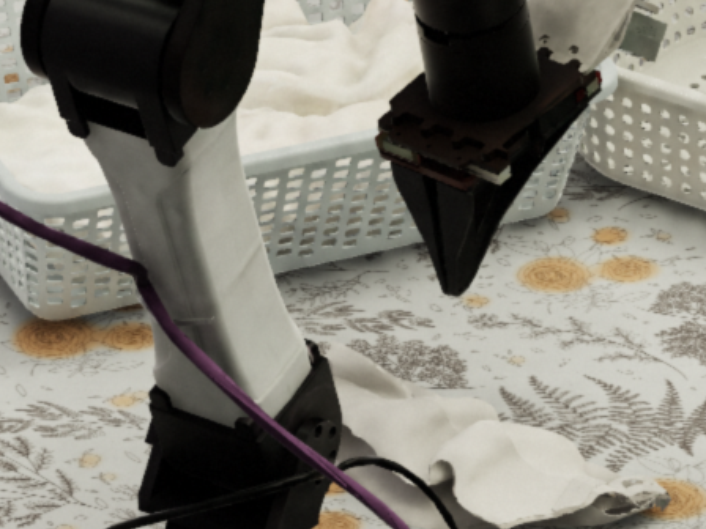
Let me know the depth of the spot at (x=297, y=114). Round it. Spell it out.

eleven feet

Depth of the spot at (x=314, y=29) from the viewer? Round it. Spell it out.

eleven feet

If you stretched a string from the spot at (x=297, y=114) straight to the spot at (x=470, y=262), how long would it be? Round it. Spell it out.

one foot

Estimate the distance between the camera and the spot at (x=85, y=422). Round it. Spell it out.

ten feet

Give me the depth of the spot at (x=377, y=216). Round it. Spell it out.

ten feet

